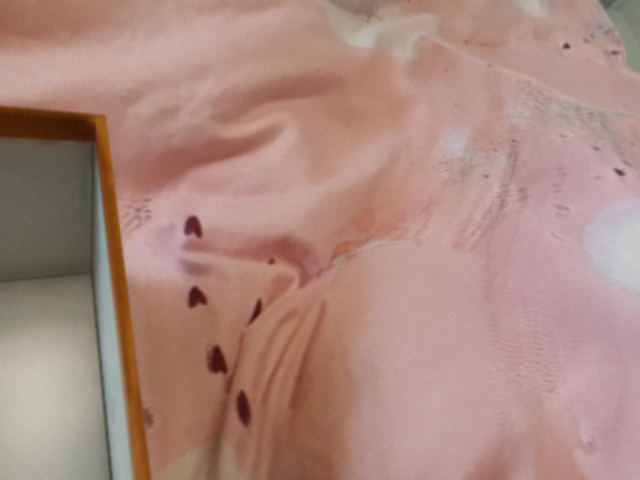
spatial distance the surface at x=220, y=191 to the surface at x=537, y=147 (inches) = 10.8
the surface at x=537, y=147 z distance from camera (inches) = 15.2
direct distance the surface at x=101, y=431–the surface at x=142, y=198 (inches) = 5.0
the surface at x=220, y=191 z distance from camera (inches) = 12.6
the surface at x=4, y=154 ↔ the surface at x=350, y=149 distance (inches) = 9.0
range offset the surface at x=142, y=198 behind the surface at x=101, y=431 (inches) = 2.6
